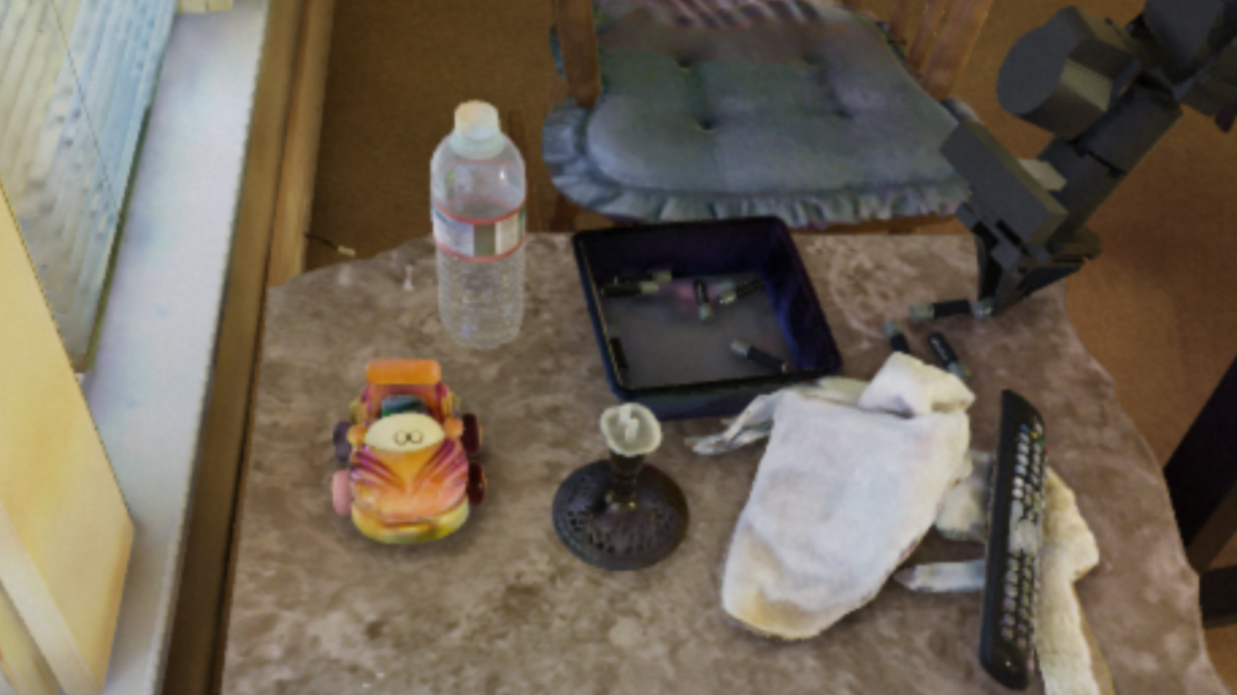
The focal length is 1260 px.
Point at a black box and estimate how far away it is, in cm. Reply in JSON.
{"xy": [678, 371], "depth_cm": 93.9}
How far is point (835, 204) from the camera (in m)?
1.274
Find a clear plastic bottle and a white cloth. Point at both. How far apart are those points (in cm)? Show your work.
Clear plastic bottle: pixel (496, 247), depth ≈ 85.8 cm
White cloth: pixel (802, 536), depth ≈ 82.8 cm
Gap across the image ≈ 28.4 cm
Depth gap = 85.8 - 82.8 = 3.0 cm
Straight-line distance = √(gap across the image² + depth gap²) = √(28.4² + 3.0²) = 28.6 cm
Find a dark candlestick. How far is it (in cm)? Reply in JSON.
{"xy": [604, 509], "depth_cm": 84.2}
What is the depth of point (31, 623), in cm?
71.6
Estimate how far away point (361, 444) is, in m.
0.808
